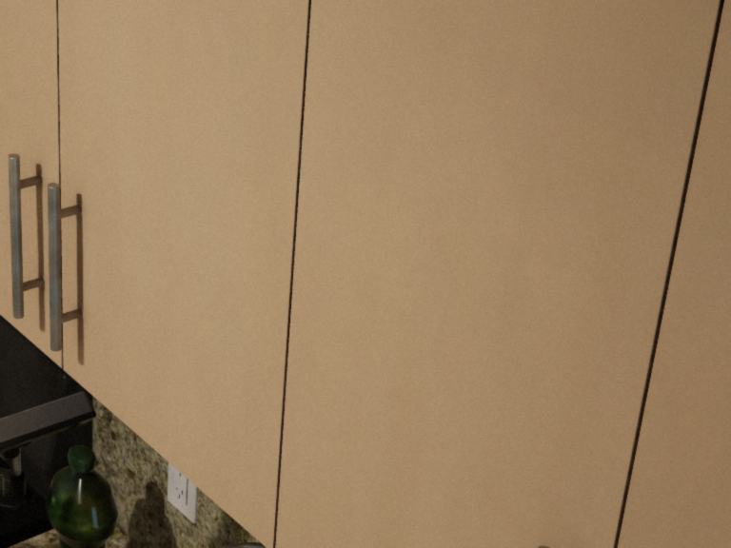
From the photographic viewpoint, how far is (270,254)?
1.46m

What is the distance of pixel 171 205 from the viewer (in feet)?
5.15

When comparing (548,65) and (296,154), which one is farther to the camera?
(296,154)

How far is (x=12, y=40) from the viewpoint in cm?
173.0

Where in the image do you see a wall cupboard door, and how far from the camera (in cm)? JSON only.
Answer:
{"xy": [148, 179], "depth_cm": 159.1}

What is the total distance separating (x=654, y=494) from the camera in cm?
116.4

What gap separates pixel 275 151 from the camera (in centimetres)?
141.2

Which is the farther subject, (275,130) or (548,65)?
(275,130)

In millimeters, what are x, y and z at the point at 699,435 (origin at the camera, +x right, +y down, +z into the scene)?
(227, 110, 1115)

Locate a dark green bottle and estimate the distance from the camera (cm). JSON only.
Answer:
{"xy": [87, 497], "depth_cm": 222.7}

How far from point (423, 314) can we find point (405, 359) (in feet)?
0.17

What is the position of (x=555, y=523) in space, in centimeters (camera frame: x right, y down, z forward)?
(14.5, 19.1, 125.7)

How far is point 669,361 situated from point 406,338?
281 millimetres

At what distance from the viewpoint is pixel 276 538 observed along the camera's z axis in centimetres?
158.5

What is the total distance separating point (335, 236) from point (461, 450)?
0.21m

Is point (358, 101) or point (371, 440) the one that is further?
point (371, 440)

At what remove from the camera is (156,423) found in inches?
67.37

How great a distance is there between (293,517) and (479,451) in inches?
11.99

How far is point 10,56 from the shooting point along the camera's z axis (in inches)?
68.62
